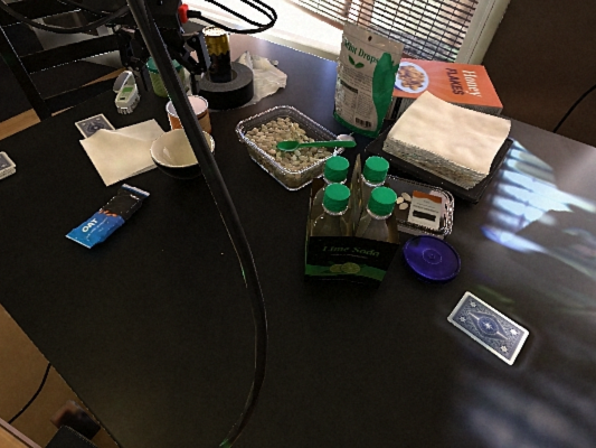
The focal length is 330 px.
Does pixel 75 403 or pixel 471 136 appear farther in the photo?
pixel 75 403

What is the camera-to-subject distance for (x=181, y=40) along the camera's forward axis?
21.10 inches

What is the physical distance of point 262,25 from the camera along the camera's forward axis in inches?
19.86

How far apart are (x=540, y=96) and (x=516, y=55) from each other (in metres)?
0.173

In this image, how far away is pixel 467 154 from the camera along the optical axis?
0.578 metres

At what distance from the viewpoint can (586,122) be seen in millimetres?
1212

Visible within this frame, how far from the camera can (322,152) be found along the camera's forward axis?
0.644 m

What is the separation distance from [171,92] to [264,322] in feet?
0.296

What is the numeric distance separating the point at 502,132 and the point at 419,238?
0.263 meters

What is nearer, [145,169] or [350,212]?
[350,212]

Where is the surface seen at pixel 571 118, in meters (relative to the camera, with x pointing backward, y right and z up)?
(-1.226, 0.954, 0.369)

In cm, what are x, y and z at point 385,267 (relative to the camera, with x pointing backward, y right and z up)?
(-45.8, 11.7, -5.8)

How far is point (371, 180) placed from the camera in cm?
43.5

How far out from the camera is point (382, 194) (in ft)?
1.294

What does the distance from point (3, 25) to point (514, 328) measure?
1.414 meters

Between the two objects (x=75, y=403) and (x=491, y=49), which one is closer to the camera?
(x=75, y=403)

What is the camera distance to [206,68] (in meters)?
0.566

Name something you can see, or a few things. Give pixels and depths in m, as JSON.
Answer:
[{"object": "playing card", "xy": [471, 314], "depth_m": 0.485}, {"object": "bottle", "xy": [331, 224], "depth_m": 0.420}, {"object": "white green pouch", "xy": [368, 98], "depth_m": 0.673}, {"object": "purple-blue round lid", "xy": [426, 250], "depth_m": 0.542}, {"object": "white sheet", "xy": [119, 150], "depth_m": 0.668}, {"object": "chair", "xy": [76, 53], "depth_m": 1.052}]
